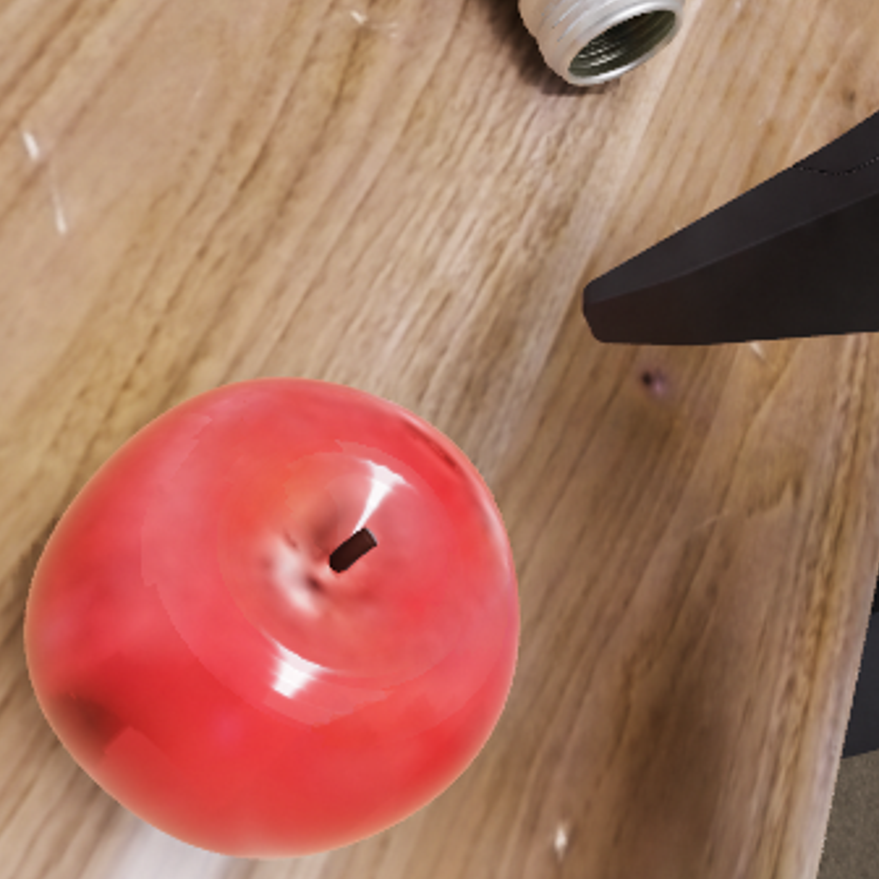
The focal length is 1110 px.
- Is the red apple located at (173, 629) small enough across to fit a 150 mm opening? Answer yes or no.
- yes
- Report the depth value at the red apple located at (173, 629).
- Depth: 137 mm.
